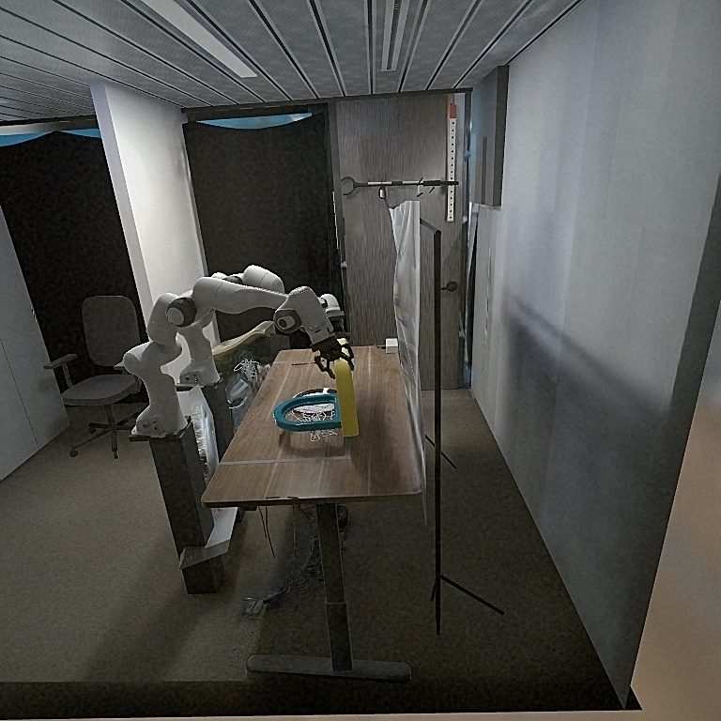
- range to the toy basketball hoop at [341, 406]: 5.5 ft
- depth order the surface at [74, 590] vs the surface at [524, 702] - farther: the surface at [74, 590]
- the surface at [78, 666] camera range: 6.5 ft
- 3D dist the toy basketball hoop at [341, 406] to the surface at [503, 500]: 5.2 ft
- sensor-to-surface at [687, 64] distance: 4.0 ft
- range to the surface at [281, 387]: 7.9 ft
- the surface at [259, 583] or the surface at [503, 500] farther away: the surface at [503, 500]
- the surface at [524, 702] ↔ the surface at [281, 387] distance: 5.4 ft
